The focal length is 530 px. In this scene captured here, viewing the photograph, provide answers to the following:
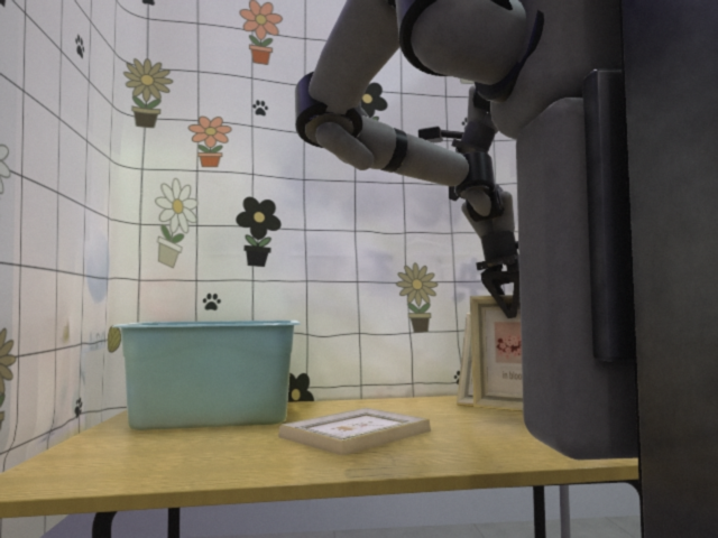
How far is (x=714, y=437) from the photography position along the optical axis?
0.292 m

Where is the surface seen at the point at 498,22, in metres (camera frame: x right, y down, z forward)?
(0.112, -0.197, 0.424)

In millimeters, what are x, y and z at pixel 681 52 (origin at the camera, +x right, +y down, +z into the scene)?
(193, -130, 318)

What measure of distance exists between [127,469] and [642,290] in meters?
0.624

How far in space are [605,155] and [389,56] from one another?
294 millimetres

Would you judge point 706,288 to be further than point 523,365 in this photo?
No

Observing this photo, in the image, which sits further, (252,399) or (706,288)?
(252,399)

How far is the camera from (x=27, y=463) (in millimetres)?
699

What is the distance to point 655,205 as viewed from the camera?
1.121ft

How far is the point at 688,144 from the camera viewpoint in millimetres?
312

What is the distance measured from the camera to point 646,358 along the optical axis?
35.1 centimetres

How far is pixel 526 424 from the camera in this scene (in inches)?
18.29

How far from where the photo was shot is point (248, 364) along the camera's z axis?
905 millimetres

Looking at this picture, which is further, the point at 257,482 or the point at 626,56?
the point at 257,482

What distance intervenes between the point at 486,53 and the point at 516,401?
632 millimetres

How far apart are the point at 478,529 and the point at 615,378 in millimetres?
2112

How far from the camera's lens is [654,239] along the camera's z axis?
1.125ft
